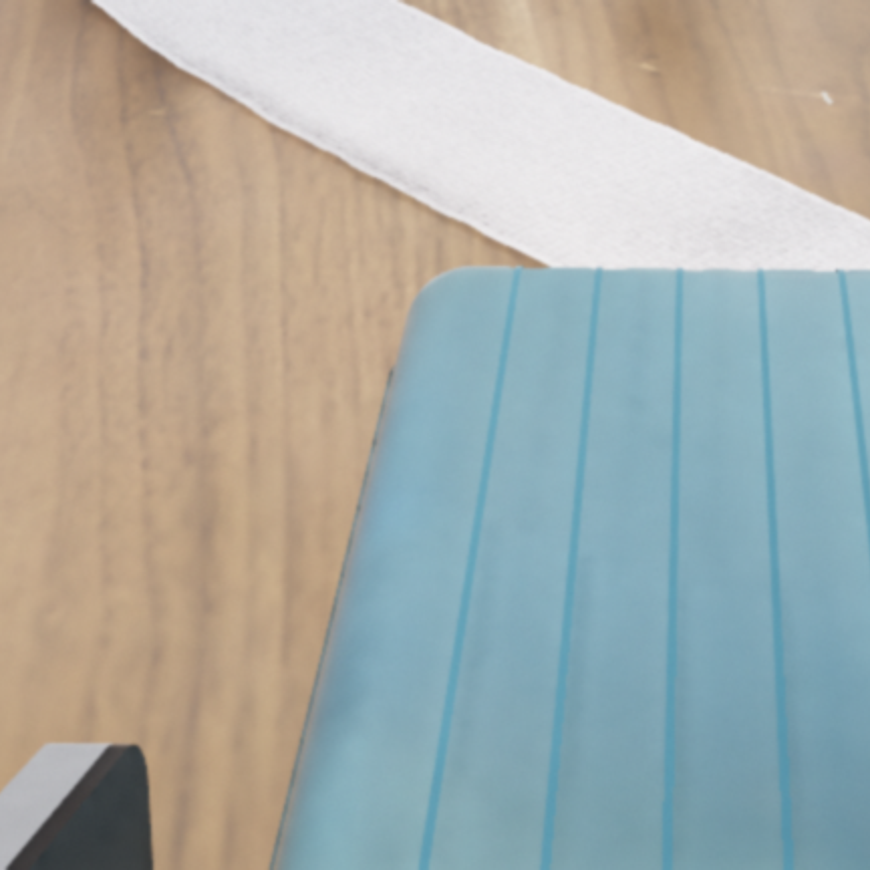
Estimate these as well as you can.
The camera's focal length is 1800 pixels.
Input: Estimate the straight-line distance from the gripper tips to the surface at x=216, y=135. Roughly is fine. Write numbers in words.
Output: Twenty-four centimetres
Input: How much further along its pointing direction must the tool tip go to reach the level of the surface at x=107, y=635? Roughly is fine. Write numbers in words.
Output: Nine centimetres
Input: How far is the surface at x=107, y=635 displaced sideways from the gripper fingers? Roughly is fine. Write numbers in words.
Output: Left by eight centimetres
